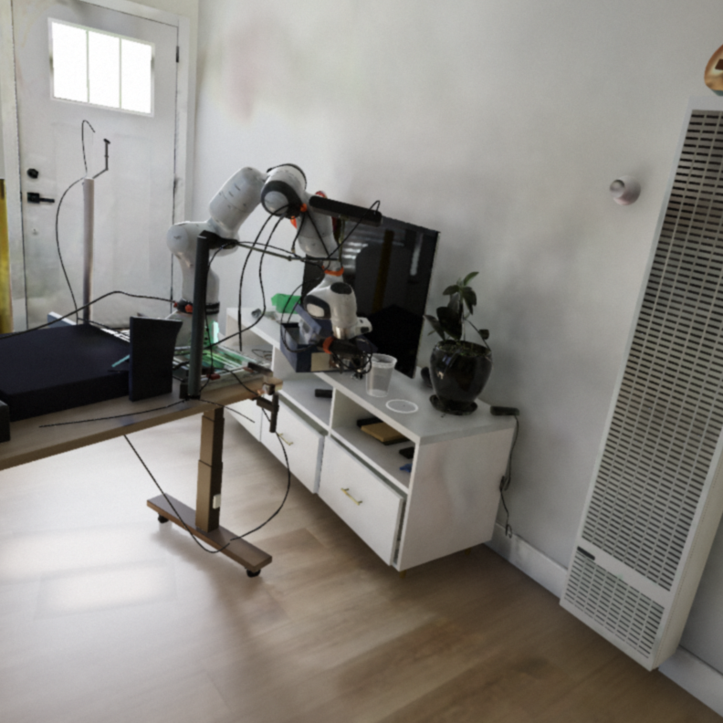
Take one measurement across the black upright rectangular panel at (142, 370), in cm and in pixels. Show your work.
Physical size ≈ 23.4 cm
Edge pixels: (138, 400), (151, 317)
Size in the image = √((151 − 138)² + (400 − 317)²) = 84 px
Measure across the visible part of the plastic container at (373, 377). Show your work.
Physical size ≈ 16.5 cm
Edge pixels: (373, 396), (384, 355)
Size in the image = √((384 − 373)² + (396 − 355)²) = 42 px
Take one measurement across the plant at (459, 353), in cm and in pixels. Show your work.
Physical size ≈ 44.3 cm
Edge pixels: (448, 286), (468, 406)
Size in the image = √((468 − 448)² + (406 − 286)²) = 122 px
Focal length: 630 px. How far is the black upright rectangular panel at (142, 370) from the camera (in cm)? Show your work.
Distance = focal length × physical size / size in the image = 630 × 23.4 / 84 = 175.5 cm
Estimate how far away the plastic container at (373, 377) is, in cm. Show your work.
Distance = focal length × physical size / size in the image = 630 × 16.5 / 42 = 247.5 cm
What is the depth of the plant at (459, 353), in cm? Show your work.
Distance = focal length × physical size / size in the image = 630 × 44.3 / 122 = 228.8 cm
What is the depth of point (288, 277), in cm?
365.2
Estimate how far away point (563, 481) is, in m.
2.311
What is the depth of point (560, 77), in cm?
215.2
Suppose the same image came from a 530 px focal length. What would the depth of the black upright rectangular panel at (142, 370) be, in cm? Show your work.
Distance = focal length × physical size / size in the image = 530 × 23.4 / 84 = 147.6 cm
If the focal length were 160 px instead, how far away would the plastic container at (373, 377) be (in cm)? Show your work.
Distance = focal length × physical size / size in the image = 160 × 16.5 / 42 = 62.9 cm
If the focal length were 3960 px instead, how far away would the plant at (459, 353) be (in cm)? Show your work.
Distance = focal length × physical size / size in the image = 3960 × 44.3 / 122 = 1437.9 cm
